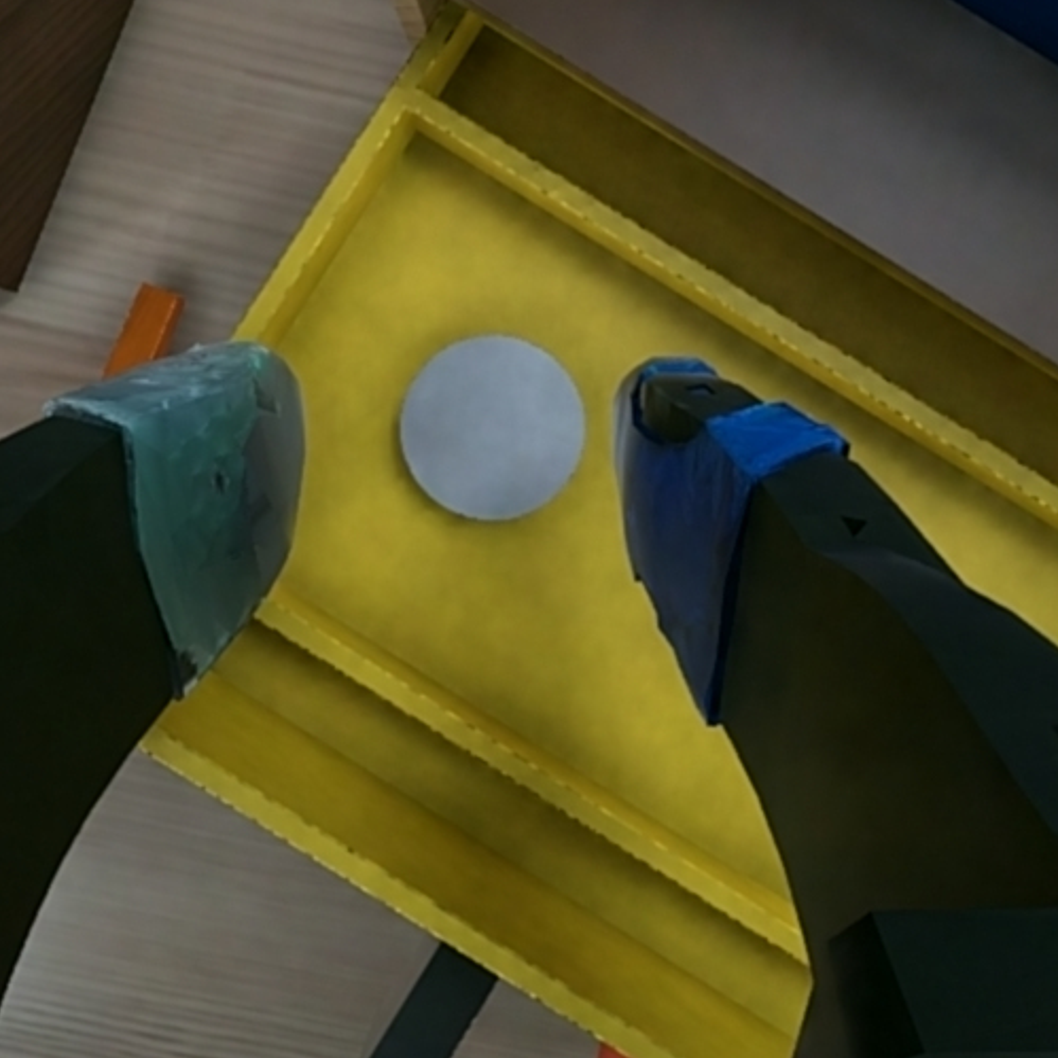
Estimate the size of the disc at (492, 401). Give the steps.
True span ≈ 2.4 cm
Edge pixels: (492, 334), (492, 519)
Span in pixels = 519 - 334 = 185 px
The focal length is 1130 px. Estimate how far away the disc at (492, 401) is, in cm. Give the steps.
Distance = focal length × true span / span in pixels = 1130 × 2.4 / 185 = 14.7 cm
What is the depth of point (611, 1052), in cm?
23.0
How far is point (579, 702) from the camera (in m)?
0.15
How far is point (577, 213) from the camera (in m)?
0.14
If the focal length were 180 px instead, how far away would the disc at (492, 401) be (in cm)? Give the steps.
Distance = focal length × true span / span in pixels = 180 × 2.4 / 185 = 2.3 cm
